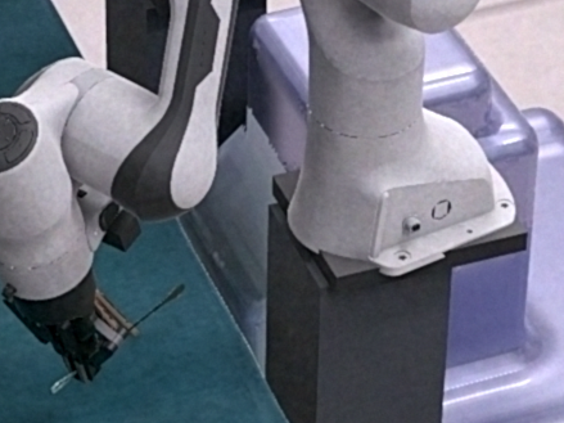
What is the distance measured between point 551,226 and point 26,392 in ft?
3.170

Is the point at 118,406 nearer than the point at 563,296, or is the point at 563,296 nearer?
the point at 118,406

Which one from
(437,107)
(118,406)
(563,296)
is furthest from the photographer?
(563,296)

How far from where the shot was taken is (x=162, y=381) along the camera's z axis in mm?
3192

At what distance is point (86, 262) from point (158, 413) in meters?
0.254

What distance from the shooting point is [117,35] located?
3.801 metres

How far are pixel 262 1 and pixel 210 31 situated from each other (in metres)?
0.882

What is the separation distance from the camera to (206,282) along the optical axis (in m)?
3.307

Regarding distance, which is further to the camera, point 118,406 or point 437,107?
point 437,107

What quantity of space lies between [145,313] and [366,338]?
0.783ft

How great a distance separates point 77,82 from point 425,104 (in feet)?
2.288

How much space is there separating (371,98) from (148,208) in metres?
0.406

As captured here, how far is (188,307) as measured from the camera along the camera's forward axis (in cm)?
327.6

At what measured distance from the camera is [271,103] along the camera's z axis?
3.594 metres

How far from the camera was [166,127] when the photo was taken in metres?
2.845

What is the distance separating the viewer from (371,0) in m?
3.105

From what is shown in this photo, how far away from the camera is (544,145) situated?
4.069 metres

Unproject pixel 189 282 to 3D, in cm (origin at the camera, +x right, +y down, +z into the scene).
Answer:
(-9.0, 6.9, 330.6)

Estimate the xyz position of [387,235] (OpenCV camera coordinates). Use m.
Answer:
(0.102, 0.024, 3.298)

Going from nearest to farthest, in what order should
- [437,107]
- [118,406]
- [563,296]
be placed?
[118,406] < [437,107] < [563,296]

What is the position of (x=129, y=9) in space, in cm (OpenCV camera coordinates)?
(-16.7, -22.0, 373.3)

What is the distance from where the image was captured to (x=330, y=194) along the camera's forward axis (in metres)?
3.285
